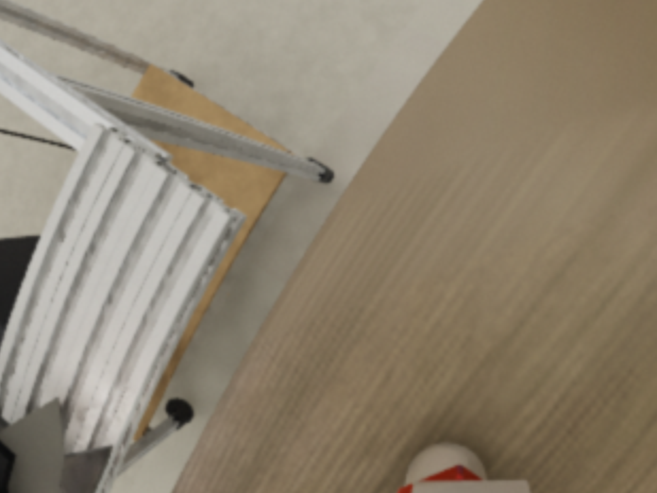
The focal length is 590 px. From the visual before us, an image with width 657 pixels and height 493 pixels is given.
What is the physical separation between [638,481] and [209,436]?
17.6 cm

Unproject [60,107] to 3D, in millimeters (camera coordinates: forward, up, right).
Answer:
(275, 73, -137)

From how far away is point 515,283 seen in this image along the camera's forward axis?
20.1cm

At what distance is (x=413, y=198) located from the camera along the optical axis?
8.20 inches

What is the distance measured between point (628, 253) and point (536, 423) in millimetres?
73

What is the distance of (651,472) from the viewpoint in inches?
7.52

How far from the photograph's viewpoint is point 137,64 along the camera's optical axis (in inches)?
32.09

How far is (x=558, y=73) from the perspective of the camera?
0.195 m

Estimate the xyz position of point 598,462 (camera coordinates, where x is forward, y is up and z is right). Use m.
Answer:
(0.196, -0.082, 0.102)

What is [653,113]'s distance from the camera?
7.37 inches

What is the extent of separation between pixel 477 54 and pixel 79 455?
0.778ft

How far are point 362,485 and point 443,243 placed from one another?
100mm

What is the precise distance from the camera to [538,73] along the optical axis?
0.196 meters

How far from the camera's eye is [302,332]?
8.64 inches

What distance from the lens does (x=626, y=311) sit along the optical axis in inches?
7.56

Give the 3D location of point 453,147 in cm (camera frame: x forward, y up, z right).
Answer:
(20.4, 3.6, 4.3)
